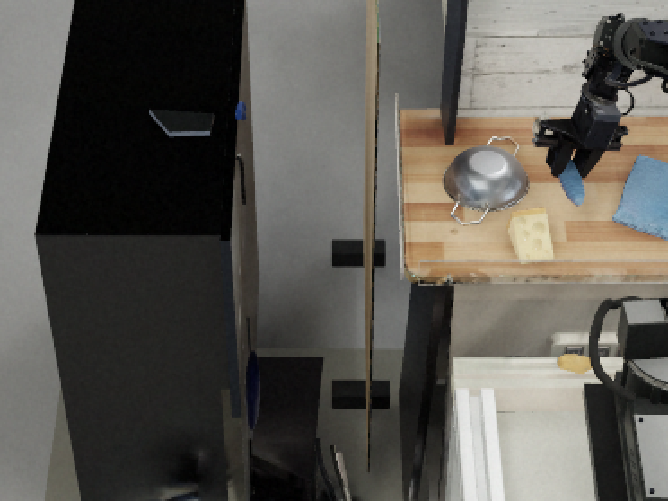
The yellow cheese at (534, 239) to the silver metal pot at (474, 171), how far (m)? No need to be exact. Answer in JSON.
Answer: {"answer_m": 0.1}
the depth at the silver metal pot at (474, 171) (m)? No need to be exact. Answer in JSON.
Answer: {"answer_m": 1.9}
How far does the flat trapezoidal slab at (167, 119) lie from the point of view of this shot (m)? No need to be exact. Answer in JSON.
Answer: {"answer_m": 1.9}
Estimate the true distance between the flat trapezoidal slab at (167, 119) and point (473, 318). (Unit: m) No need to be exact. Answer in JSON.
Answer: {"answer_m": 0.4}
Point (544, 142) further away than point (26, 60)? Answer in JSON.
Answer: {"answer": false}
